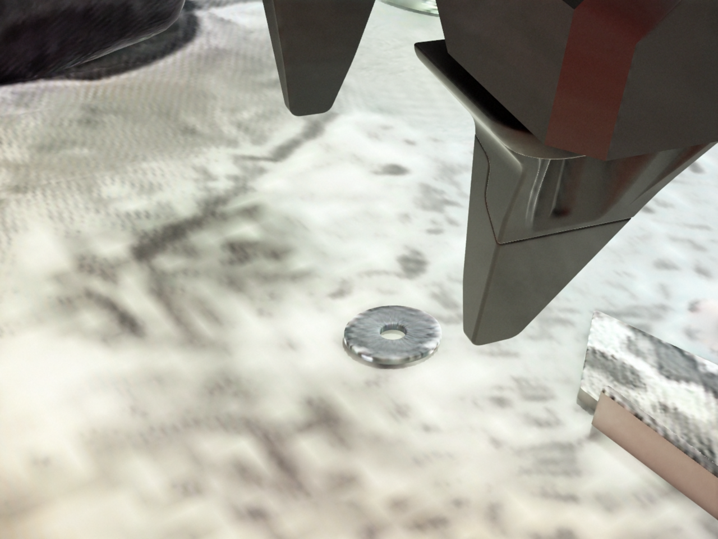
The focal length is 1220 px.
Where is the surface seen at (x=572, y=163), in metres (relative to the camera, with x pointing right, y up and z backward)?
(0.036, 0.018, -0.202)

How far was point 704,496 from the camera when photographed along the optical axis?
259 mm

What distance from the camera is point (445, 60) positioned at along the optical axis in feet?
0.581

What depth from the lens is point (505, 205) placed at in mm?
198

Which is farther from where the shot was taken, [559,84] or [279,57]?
[279,57]

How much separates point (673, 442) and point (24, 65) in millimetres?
241

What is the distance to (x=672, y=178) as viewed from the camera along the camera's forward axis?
21.0cm

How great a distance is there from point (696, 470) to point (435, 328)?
0.074 m

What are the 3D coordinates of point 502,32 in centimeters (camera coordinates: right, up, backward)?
(1.8, 3.0, -15.6)

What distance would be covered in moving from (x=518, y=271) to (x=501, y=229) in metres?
0.016

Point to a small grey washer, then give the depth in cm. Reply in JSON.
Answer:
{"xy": [363, 329], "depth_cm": 30.0}

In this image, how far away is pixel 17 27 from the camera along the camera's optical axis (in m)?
0.384

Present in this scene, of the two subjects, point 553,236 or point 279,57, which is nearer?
point 553,236

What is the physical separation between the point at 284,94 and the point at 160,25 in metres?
0.123

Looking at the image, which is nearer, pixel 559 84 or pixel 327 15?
pixel 559 84

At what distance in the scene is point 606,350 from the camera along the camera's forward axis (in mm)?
294

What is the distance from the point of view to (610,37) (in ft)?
0.465

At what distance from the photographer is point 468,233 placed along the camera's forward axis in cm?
21.6
